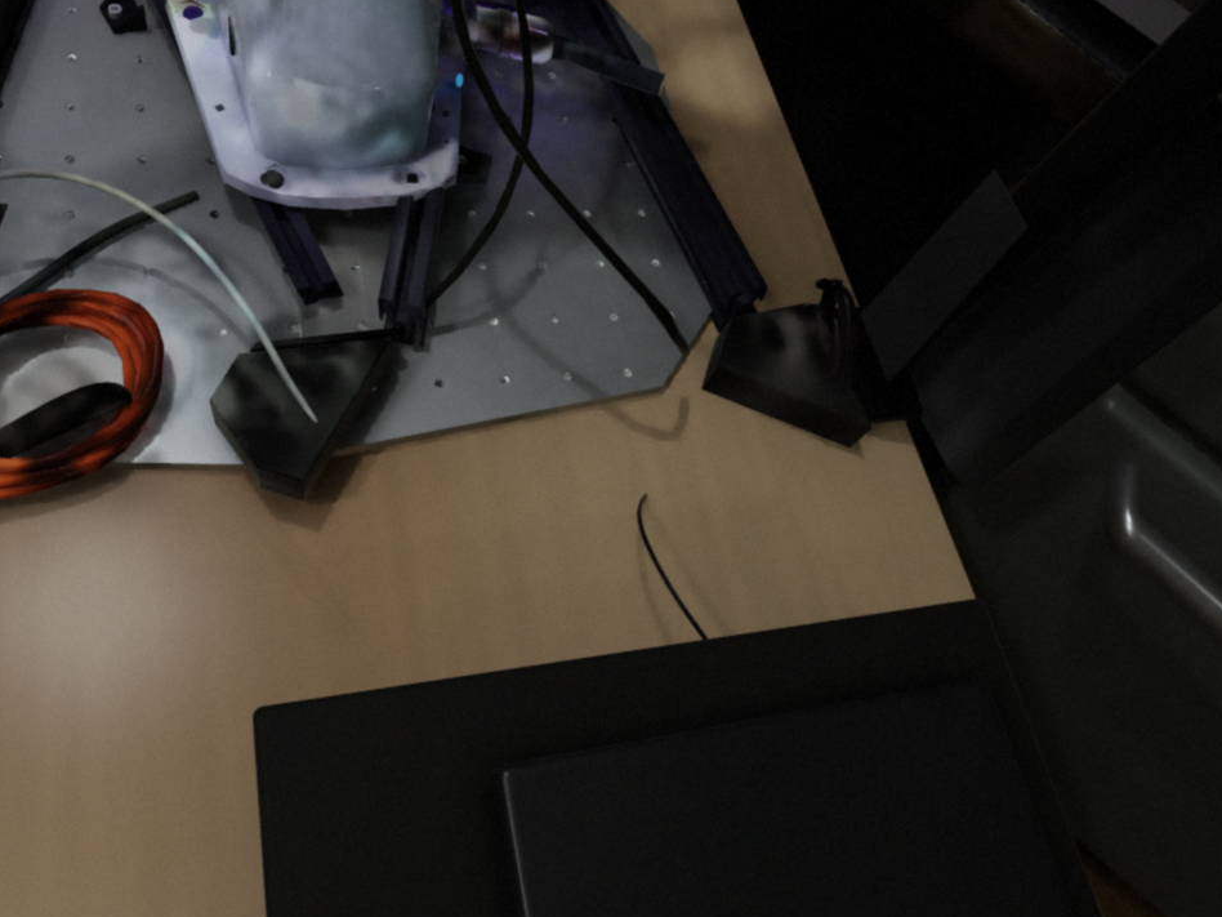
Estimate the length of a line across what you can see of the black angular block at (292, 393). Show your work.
True size ≈ 6.9 cm
Endpoints: (235, 358), (349, 427)
Apparent size = √((349 − 235)² + (427 − 358)²) = 133 px
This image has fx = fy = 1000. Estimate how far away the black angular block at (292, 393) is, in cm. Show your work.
Depth = focal length × true size ÷ apparent size = 1000 × 6.9 ÷ 133 = 51.9 cm
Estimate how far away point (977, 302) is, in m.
0.563
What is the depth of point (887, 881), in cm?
40.8
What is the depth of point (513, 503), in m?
0.565
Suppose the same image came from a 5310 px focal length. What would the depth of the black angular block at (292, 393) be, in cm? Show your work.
Depth = focal length × true size ÷ apparent size = 5310 × 6.9 ÷ 133 = 275.5 cm
